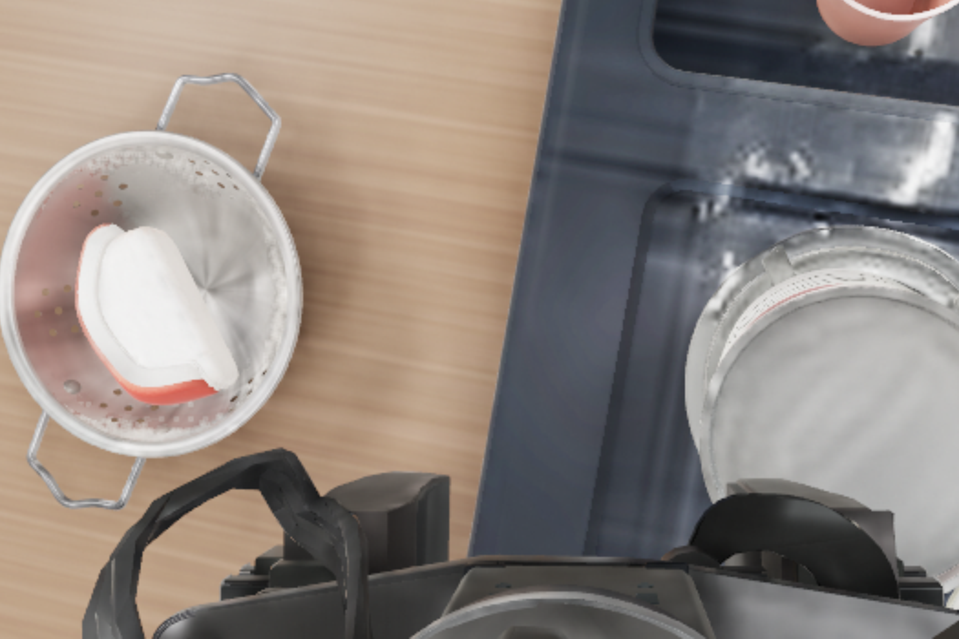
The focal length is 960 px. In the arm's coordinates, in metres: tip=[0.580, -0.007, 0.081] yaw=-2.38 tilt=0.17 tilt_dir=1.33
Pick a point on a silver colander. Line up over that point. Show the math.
Silver colander: pixel (243, 278)
Spot straight below the gripper: (633, 445)
Offset right in the picture ≈ -0.133 m
Offset up in the picture ≈ 0.044 m
Picture right, in the arm's axes = (cos(yaw), sin(yaw)) = (cos(-2.38), sin(-2.38)) = (-0.724, -0.690)
Picture up, in the arm's axes = (-sin(yaw), cos(yaw)) = (0.690, -0.724)
Move = offset right · picture right + offset up · picture up = -0.133 · (-0.724, -0.690) + 0.044 · (0.690, -0.724) = (0.127, 0.060) m
Target = tip + move = (0.580, -0.007) + (0.127, 0.060) = (0.707, 0.053) m
Length of the move = √(0.127² + 0.060²) = 0.140 m
Lined up before the move (within 0.02 m)? 0.140 ≥ 0.02, so no
